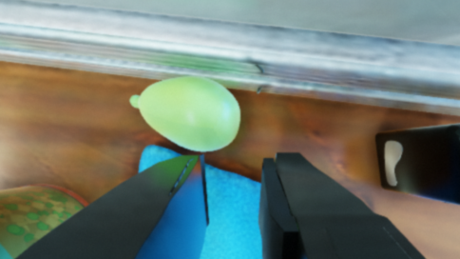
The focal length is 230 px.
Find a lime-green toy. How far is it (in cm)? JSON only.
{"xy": [189, 112], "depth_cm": 7.6}
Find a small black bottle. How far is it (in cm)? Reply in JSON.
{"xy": [421, 163], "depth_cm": 7.7}
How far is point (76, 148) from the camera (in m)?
0.111
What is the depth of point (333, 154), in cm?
10.6
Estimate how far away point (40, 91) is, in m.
0.111
